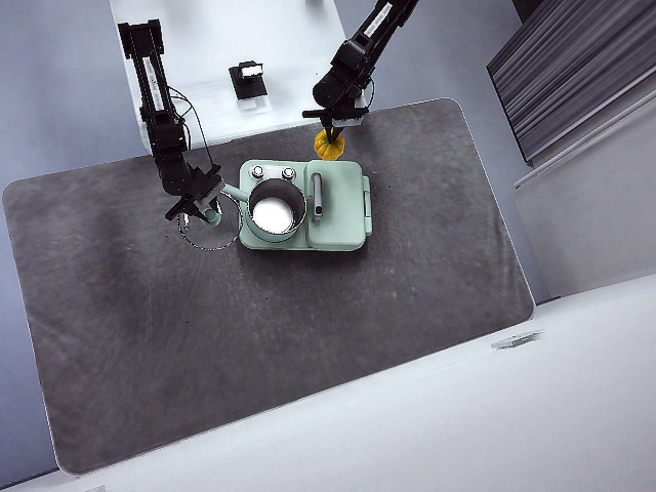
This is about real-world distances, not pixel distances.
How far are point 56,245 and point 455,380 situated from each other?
110.7 centimetres

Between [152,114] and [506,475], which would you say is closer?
[506,475]

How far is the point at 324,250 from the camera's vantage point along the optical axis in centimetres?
156.9

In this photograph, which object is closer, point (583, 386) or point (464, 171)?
point (583, 386)

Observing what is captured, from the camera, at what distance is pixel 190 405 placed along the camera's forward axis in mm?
1423

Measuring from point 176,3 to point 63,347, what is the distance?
1.060 metres

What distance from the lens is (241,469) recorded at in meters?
0.690

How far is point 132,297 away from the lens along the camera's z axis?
4.783 ft

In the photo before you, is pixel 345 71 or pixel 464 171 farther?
pixel 464 171

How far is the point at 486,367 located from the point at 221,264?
0.850 m

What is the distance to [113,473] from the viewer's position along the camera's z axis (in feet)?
3.883

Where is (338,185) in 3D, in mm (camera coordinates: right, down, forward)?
(31, -174, 1568)

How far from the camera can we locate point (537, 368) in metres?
0.723

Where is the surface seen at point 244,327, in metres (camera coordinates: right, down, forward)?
(-0.228, 0.223, 1.501)

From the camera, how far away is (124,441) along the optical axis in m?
1.370

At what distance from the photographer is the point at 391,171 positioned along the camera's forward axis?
1.715 m

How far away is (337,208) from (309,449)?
0.943 m
